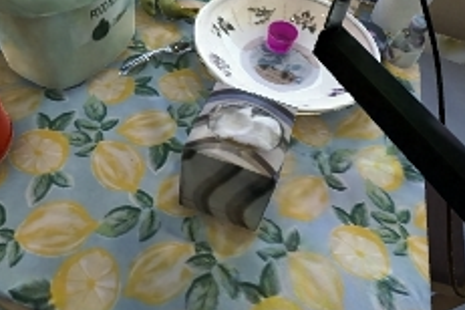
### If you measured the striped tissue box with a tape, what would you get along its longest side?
171 millimetres.

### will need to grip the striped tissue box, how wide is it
107 millimetres.

